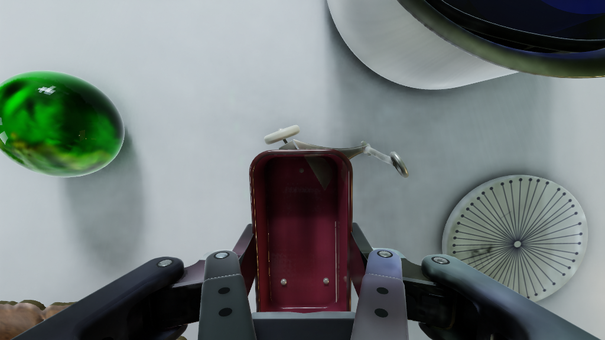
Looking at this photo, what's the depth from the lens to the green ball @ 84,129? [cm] ~15.2 cm
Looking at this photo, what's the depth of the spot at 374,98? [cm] ~18.7 cm
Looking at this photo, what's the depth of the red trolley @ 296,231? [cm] ~14.5 cm
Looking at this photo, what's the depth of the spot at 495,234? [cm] ~19.2 cm
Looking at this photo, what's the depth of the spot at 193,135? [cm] ~19.3 cm
